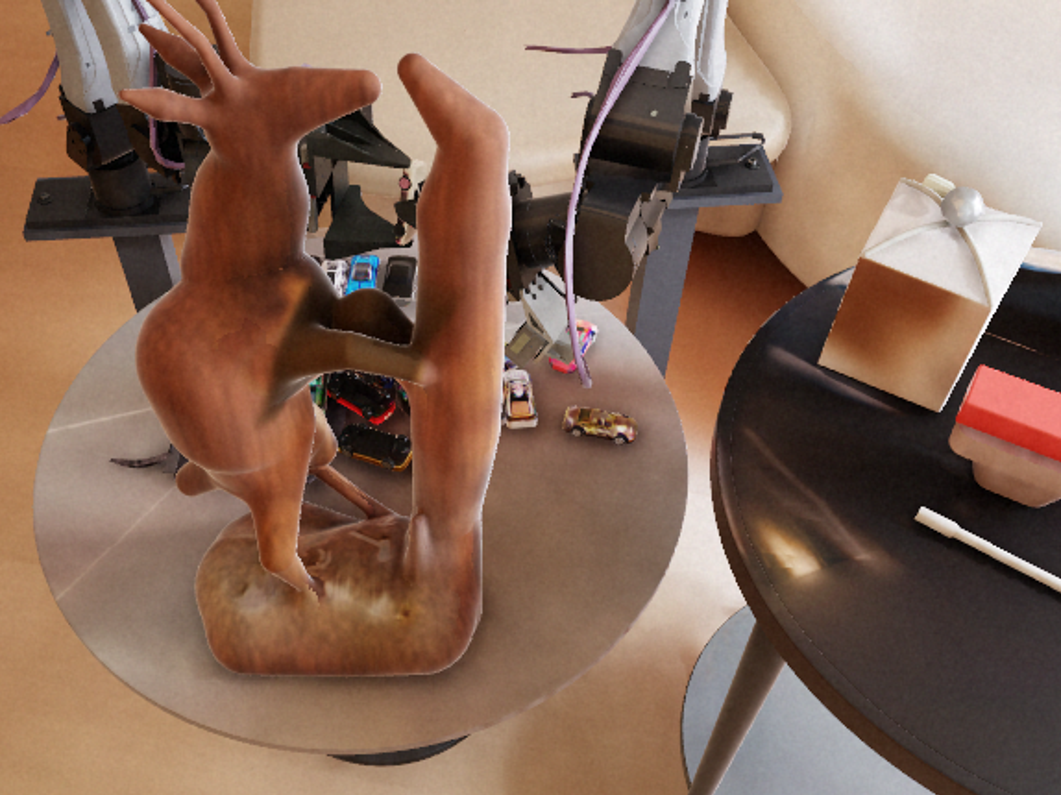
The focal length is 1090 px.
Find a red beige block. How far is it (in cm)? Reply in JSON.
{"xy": [1015, 452], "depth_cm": 69.6}
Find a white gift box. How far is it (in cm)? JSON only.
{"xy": [956, 254], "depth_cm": 71.7}
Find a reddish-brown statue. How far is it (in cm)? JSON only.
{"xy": [302, 555], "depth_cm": 83.7}
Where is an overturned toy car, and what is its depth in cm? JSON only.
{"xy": [396, 457], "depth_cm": 97.0}
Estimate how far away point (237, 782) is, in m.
1.204
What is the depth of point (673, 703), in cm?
126.4
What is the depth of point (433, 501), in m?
0.747
